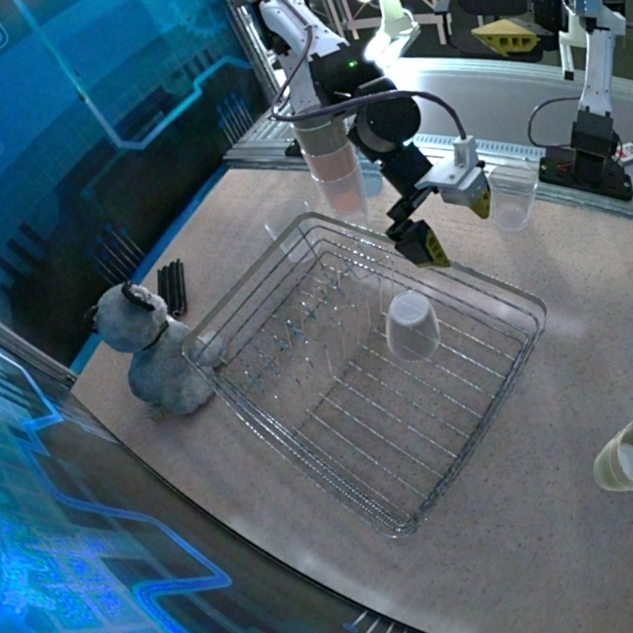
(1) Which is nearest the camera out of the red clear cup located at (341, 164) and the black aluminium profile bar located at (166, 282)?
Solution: the red clear cup
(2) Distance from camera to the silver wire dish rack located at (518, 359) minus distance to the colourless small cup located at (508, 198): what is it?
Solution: approx. -9.1 cm
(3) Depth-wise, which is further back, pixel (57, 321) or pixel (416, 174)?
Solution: pixel (57, 321)
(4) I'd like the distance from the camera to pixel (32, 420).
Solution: approx. 38.8 cm
